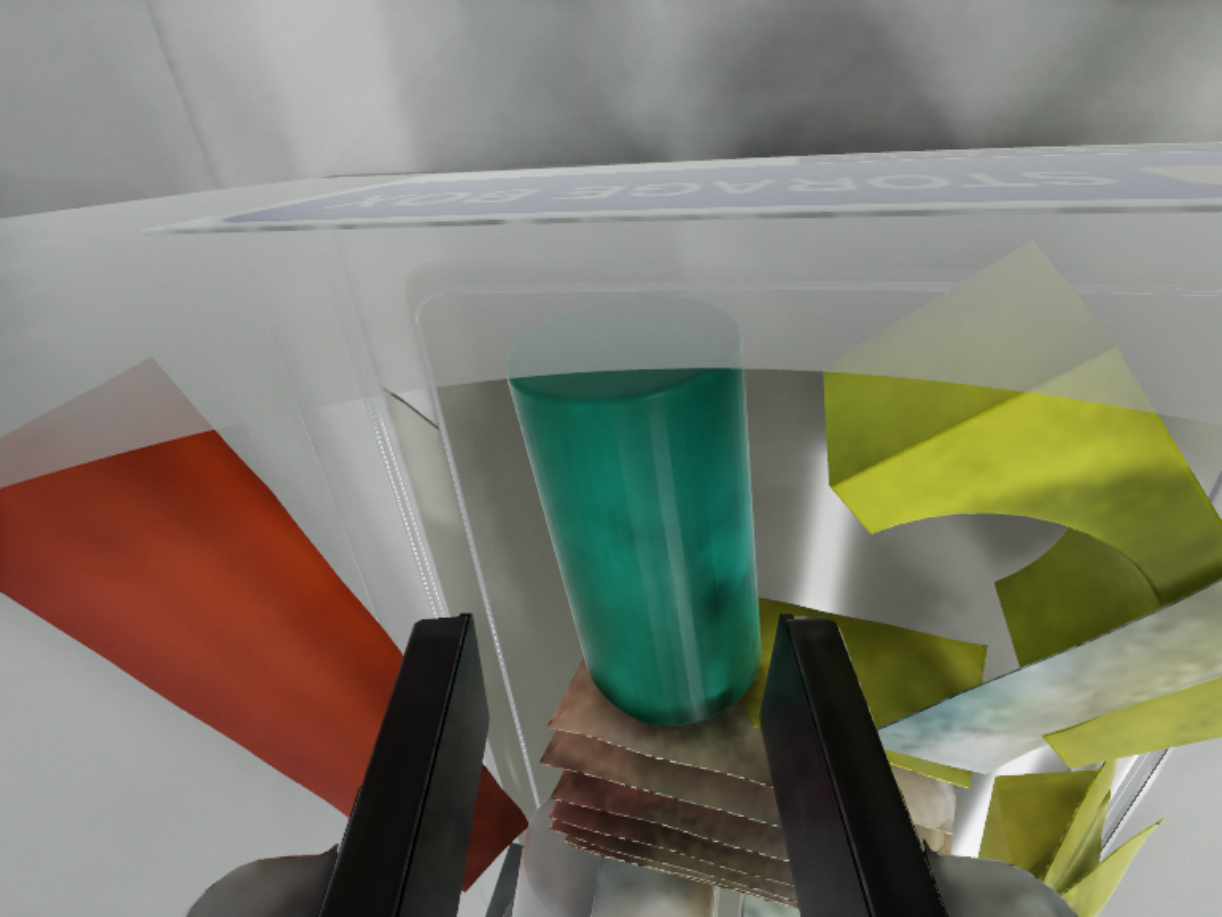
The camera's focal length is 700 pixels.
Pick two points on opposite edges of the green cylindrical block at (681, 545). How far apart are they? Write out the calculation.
Actual span ≈ 2.8 cm
Endpoints: (555, 553), (753, 541)
Apparent span = √((753 − 555)² + (553 − 541)²) = 198 px
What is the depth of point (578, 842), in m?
0.125
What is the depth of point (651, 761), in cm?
11.1
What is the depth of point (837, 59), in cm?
8.2
